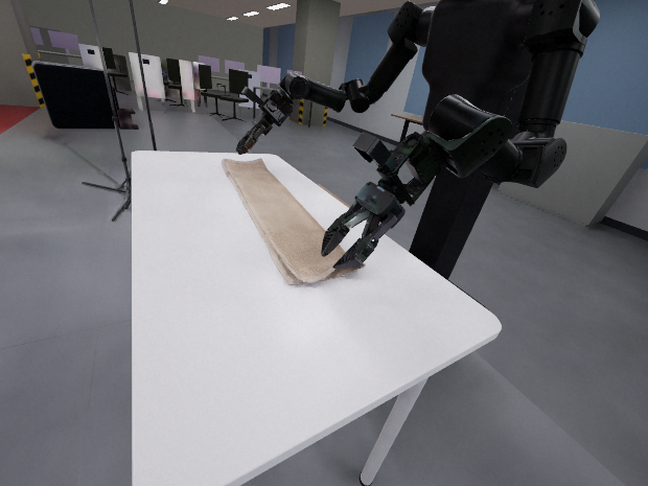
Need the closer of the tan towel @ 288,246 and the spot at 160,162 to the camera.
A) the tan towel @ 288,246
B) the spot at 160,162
A
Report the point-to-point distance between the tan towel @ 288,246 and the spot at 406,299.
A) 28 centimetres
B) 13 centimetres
A
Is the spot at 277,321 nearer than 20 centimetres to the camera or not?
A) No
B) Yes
A
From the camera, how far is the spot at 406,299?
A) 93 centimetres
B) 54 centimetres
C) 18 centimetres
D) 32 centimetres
B
